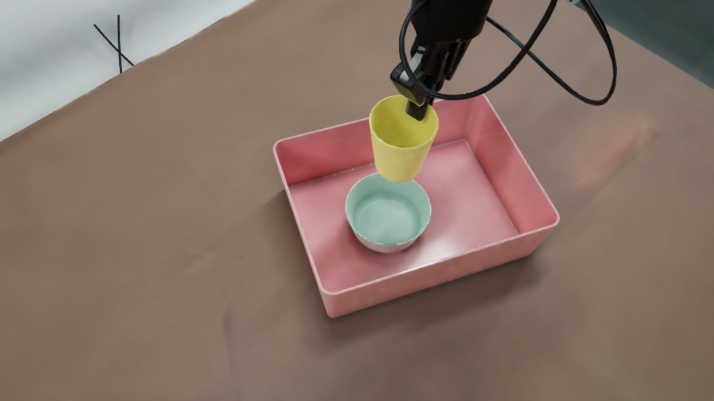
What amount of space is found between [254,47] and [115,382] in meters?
0.599

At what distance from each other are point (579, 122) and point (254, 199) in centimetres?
54.6

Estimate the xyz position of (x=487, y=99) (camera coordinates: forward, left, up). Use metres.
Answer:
(0.833, -0.190, 0.147)

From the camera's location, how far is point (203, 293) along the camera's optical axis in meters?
0.770

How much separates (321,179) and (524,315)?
35.1 cm

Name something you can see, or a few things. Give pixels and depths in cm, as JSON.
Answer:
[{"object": "light green bowl", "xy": [402, 221], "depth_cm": 83.1}, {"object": "yellow cup", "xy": [392, 159], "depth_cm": 63.2}]

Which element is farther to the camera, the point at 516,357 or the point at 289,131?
the point at 289,131

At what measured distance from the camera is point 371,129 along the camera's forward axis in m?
0.619

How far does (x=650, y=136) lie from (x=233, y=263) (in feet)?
2.290

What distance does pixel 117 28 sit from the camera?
3.364ft

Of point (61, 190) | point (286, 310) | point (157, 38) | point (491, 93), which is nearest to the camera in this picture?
point (286, 310)

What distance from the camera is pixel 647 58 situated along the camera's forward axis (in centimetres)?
103.5

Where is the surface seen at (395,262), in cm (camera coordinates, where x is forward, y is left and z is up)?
(80.0, -5.4, -8.6)

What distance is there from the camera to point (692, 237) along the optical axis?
0.839m

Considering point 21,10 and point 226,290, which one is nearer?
point 226,290

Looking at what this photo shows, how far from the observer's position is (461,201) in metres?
0.857

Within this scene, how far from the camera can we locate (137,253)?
31.41 inches

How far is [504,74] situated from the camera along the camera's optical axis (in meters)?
0.428
